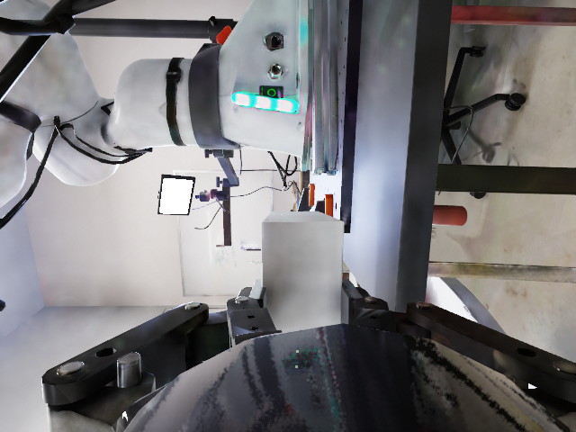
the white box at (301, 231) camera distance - 15 centimeters
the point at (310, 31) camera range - 47 centimeters
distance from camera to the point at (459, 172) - 45 centimeters
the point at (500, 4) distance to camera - 144 centimeters
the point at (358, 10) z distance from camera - 31 centimeters
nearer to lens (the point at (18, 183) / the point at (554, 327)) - The point at (18, 183)
